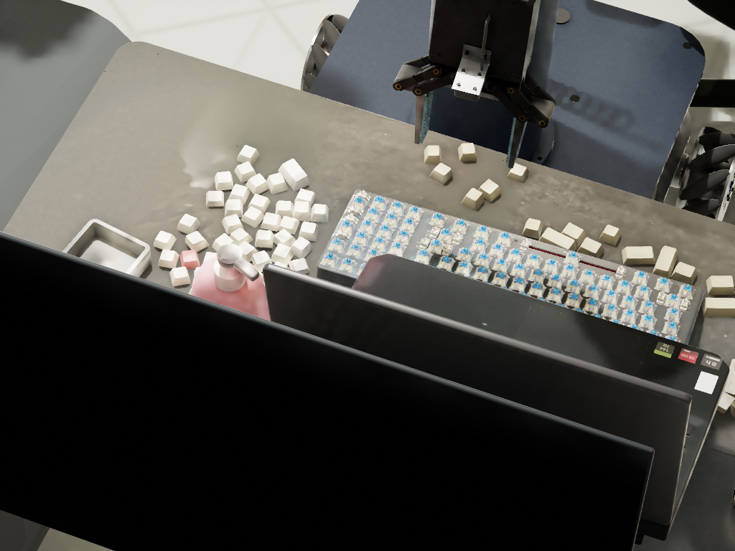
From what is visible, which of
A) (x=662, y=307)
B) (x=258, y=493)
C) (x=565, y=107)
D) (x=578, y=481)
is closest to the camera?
(x=578, y=481)

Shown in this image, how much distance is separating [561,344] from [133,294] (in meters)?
0.510

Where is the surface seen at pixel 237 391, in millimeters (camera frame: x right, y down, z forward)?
(-108, 96, 2006)

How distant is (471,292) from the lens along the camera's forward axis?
92.34 inches

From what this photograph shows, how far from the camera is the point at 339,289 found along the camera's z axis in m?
1.975

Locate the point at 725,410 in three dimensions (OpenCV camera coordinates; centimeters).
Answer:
(35.2, 13.2, 237.9)

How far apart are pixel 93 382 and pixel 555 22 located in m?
1.092

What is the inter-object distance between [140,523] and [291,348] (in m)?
0.382

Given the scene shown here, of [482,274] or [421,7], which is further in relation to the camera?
[421,7]

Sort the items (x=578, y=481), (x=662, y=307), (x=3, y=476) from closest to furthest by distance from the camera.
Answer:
(x=578, y=481)
(x=3, y=476)
(x=662, y=307)

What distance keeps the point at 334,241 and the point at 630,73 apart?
91.6 centimetres

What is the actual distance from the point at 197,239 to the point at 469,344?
59.4cm

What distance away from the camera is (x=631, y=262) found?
8.207 ft

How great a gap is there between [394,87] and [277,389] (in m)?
0.476

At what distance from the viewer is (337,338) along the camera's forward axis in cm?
204.7

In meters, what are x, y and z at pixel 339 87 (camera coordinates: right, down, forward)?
(-0.037, -0.251, 3.227)

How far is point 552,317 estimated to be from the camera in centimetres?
232.8

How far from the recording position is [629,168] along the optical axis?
124.25 inches

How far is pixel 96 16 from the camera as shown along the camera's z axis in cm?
270.4

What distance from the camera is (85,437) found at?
215.5 centimetres

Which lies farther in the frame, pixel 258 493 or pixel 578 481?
pixel 258 493

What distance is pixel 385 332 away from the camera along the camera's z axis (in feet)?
6.576

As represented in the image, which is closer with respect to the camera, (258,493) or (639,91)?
(258,493)
